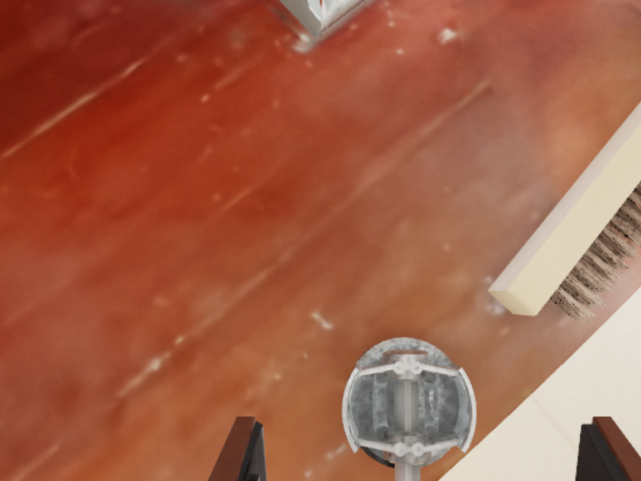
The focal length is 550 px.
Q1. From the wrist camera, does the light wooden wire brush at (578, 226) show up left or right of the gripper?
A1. right

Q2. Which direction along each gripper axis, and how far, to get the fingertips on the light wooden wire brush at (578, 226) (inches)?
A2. right 3.0 inches, up 0.8 inches, forward 4.2 inches

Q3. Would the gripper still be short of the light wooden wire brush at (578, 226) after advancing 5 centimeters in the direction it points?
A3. yes

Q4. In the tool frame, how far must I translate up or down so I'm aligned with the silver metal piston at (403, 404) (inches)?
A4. down 1.6 inches

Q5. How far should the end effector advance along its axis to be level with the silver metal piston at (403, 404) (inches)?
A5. 3.0 inches

